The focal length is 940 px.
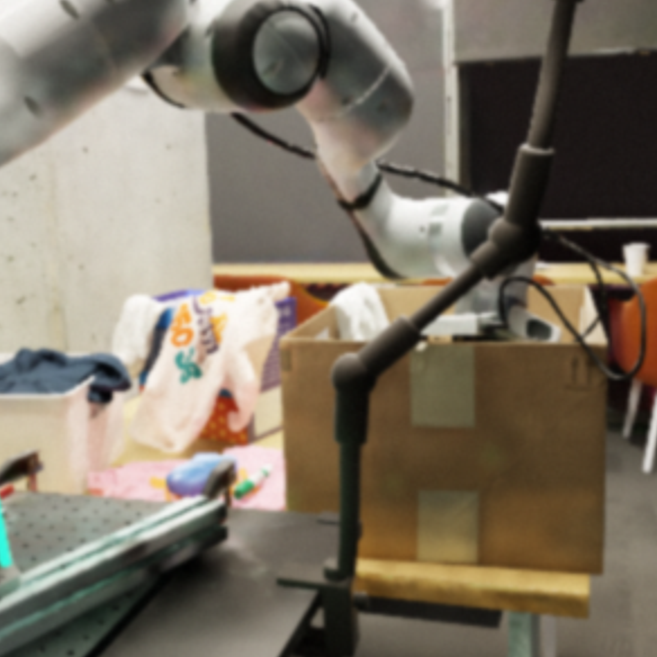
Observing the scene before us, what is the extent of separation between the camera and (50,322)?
1665 millimetres

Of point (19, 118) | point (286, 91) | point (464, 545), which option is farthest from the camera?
point (464, 545)

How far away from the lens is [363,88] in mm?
919

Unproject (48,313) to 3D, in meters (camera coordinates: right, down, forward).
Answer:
(-0.505, -0.026, 1.663)

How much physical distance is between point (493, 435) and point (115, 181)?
1.10m

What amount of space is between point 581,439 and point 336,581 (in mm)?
341

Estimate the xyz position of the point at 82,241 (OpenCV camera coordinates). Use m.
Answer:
(-0.461, -0.162, 1.734)

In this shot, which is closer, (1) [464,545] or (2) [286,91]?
(2) [286,91]

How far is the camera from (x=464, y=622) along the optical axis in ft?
3.60

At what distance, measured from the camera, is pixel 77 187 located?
1717mm

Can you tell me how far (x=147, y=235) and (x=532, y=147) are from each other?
4.727 ft

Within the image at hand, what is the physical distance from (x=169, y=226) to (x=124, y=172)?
0.781 feet

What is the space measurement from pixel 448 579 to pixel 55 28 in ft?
2.30

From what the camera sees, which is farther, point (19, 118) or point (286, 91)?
point (286, 91)

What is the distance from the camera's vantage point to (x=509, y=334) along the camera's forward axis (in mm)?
1135

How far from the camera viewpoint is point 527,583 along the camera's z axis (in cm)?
103.5

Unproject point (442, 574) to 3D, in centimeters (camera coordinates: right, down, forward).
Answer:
(12.8, 27.9, 106.1)

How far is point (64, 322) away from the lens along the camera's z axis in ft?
5.49

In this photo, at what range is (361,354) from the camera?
70.4cm

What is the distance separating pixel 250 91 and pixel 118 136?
115.1 cm

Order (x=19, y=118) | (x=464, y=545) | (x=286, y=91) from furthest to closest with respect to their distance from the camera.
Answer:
(x=464, y=545), (x=286, y=91), (x=19, y=118)

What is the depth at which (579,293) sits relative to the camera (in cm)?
144.5
